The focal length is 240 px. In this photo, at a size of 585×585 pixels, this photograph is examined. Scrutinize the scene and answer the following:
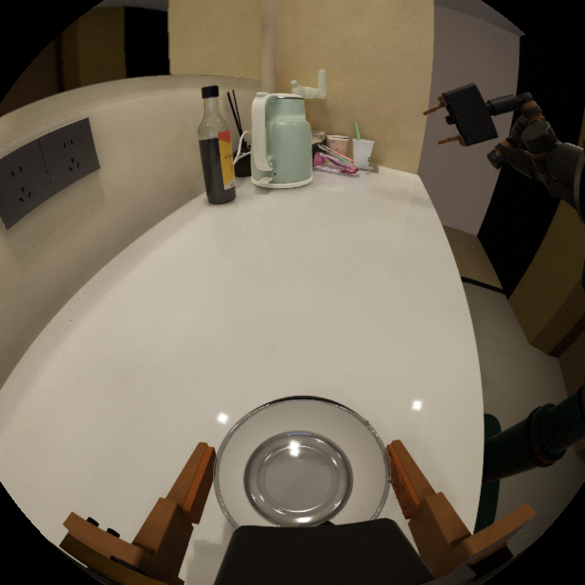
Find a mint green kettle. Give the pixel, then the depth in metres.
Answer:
(277,125), 0.425 metres

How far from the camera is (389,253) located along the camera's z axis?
0.334m

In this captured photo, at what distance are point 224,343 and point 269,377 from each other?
0.057m

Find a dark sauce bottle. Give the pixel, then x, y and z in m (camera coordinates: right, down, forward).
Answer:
[221, 179], at (-0.140, -0.223, 0.425)

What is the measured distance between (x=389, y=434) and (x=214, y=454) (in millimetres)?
140

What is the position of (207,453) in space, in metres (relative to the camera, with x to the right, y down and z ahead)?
(-0.035, 0.067, 0.079)

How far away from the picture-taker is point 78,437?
0.131m

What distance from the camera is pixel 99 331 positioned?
22.5cm

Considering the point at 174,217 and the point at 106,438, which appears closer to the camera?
the point at 106,438

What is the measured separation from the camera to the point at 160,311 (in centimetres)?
25.1

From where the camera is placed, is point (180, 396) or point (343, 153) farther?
point (343, 153)

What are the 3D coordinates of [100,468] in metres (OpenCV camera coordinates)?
(-0.165, 0.151, 0.117)

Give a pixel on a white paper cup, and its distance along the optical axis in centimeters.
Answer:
(364, 158), 68.0 centimeters

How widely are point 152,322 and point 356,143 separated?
754mm

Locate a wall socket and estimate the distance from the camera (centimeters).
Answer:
(57, 157), 17.1 centimeters

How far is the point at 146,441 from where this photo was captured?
146 mm

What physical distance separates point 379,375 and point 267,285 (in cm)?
16.1

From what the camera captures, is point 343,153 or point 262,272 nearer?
point 262,272

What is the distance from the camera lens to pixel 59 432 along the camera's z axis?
0.128 meters

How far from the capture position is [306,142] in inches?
18.55

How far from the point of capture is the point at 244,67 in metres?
0.452
